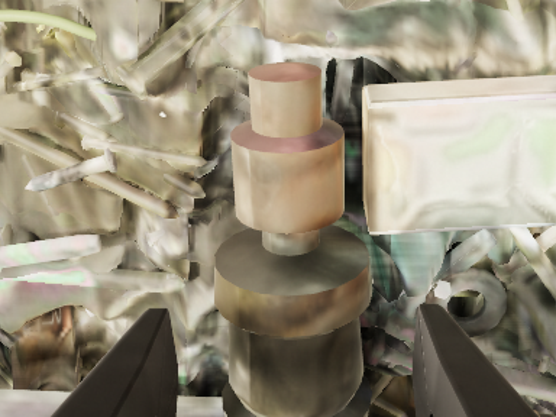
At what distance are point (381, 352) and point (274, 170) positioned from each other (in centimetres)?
3.6

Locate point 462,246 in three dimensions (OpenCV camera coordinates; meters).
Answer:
(0.028, 0.006, 0.117)

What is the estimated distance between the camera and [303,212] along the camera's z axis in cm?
10.0

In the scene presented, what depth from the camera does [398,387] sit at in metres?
0.14

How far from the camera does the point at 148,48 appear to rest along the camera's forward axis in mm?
118

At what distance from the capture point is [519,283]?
126mm

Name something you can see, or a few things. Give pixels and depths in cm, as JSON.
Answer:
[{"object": "stepped metal cylinder", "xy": [298, 332], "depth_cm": 10.3}, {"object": "white plate", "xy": [524, 155], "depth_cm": 10.3}]

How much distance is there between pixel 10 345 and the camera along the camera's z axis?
0.15m

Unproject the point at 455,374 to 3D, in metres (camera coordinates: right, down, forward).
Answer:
(0.020, 0.018, 0.087)

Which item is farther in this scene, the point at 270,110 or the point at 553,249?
the point at 553,249

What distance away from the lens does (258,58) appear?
0.392 ft

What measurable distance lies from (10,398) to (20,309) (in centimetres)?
2.2

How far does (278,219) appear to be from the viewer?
0.10m

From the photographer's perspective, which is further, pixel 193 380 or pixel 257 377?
pixel 193 380

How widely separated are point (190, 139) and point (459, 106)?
4.4cm

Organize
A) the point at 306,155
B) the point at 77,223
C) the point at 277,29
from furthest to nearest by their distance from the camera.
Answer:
the point at 77,223
the point at 277,29
the point at 306,155

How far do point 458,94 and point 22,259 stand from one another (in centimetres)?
7.9

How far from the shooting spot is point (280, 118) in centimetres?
9.7
